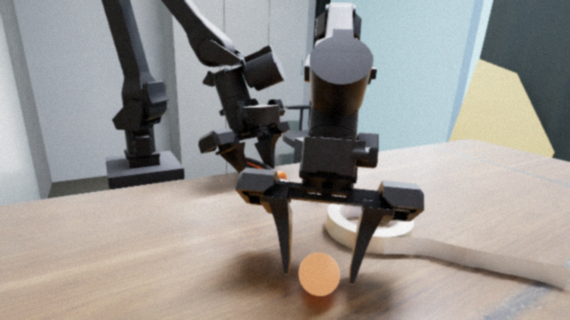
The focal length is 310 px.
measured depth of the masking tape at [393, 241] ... 15.0 inches.
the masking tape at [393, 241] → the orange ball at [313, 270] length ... 5.3 inches.
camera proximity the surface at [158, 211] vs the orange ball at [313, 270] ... The orange ball at [313, 270].
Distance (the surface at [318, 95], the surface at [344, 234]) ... 7.4 inches.
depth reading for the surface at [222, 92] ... 22.8 inches.
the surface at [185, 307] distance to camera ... 11.6 inches.
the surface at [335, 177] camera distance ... 12.5 inches.
